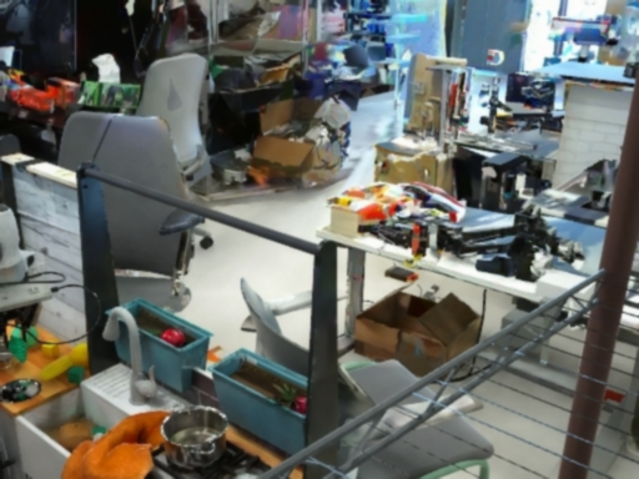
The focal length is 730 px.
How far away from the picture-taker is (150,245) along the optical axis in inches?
99.00

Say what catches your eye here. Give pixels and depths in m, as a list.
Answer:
- faucet (112, 331): 1.645 m
- large steel pot (187, 437): 1.479 m
- green toy (19, 346): 1.665 m

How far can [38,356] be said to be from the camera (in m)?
1.826

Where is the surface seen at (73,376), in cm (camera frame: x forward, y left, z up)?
(170.7, 57.5, -31.9)

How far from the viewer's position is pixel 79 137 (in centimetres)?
240.9

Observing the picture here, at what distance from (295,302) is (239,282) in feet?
5.662

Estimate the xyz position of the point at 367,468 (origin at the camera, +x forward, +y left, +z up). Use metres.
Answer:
(1.641, -0.108, -0.514)

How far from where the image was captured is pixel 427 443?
5.671 feet

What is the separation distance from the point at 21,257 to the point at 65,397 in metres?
0.350

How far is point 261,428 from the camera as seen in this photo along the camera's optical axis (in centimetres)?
144.7

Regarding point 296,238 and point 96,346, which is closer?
point 296,238

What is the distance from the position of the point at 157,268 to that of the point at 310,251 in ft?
4.681

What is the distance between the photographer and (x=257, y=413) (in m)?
1.433

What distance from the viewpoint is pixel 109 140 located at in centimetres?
241.2

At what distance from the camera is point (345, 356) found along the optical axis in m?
2.975

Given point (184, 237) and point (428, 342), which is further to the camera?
point (428, 342)

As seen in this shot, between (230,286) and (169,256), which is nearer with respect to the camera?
(169,256)

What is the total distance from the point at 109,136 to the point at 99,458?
1.276 meters
